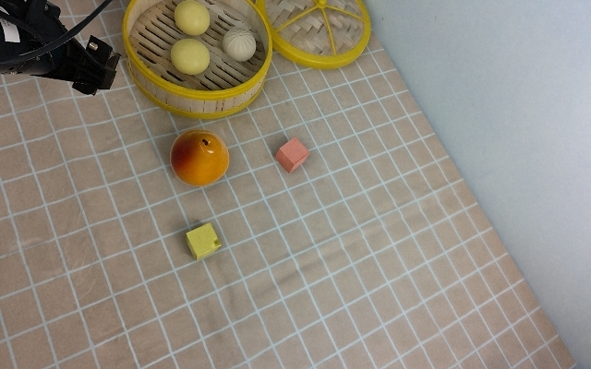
[request] The pink cube at (293, 160) and pixel (326, 63): distance? (Unit: mm) Just the number.
[reply] 213
[request] Is the gap between the camera and the pink cube at (293, 160) smaller than 1000 millimeters? Yes or no?
[reply] Yes
[request] What's the straight distance from the orange fruit at (203, 168) over to the yellow cube at (199, 236)? (Unit: mm) Just the number.
[reply] 89
[request] For this image, determine the depth of the white bun at (243, 45). (Unit: mm) Just the number.
[reply] 641
